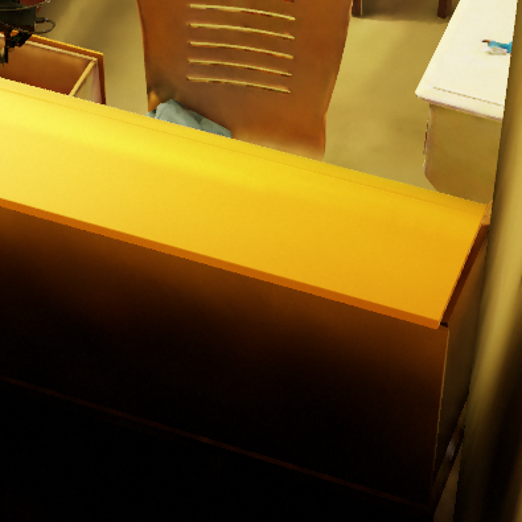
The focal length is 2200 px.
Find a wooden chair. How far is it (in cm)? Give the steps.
Location: (272, 124)
Endpoints: (140, 24), (340, 62)
Apparent size = √((340 − 140)² + (62 − 24)²) = 204 px
Actual size ≈ 40.3 cm
Distance from the camera = focal length × actual size / apparent size = 2200 × 40.3 / 204 = 434.6 cm
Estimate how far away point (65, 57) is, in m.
4.17
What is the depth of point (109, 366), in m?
3.43
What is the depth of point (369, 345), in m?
3.14
